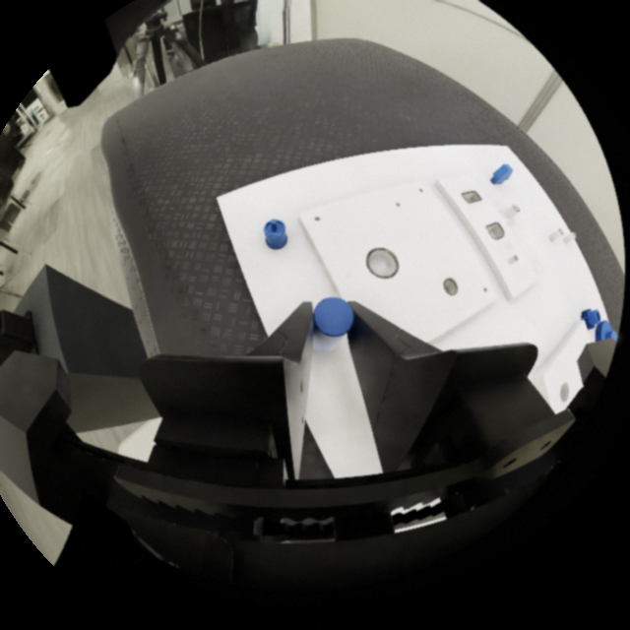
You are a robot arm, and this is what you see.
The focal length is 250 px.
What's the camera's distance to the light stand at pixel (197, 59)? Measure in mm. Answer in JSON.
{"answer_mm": 295}
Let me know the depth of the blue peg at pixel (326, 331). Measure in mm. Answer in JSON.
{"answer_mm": 94}
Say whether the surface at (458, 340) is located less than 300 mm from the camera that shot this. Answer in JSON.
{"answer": true}
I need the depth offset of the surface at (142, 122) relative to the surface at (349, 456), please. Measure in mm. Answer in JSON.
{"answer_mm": 83}
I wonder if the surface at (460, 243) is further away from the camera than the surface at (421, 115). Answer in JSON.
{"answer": false}
